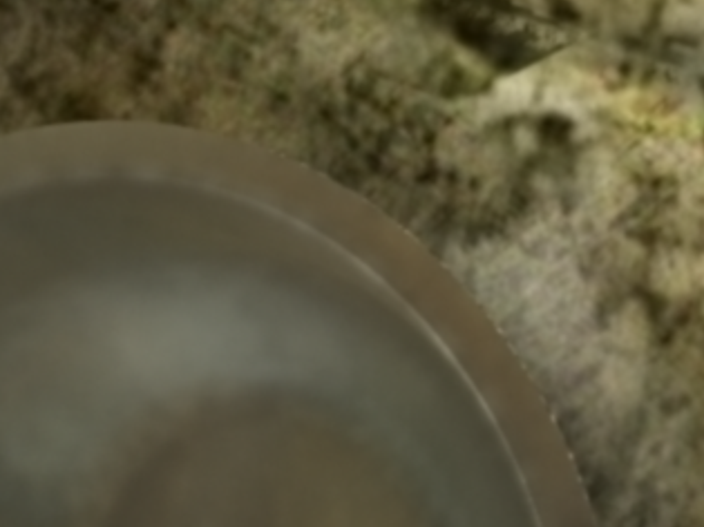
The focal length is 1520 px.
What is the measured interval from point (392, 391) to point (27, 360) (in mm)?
57

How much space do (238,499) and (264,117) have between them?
0.197ft

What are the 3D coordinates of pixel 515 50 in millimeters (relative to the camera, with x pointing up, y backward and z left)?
(33, -232, -25)

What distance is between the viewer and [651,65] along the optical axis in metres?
0.223

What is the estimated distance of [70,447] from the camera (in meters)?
0.249

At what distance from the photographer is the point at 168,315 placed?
23.7 cm

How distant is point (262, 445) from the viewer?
241mm

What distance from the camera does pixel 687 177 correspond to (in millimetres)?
220

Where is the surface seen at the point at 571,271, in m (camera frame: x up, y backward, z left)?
(-0.001, -0.226, -0.033)

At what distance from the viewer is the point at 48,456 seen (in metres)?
0.249

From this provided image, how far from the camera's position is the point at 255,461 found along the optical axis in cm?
24.1

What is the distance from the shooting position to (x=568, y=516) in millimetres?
171

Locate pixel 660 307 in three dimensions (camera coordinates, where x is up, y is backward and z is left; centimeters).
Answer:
(-0.6, -22.0, -4.5)

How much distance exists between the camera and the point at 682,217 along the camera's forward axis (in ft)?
0.721
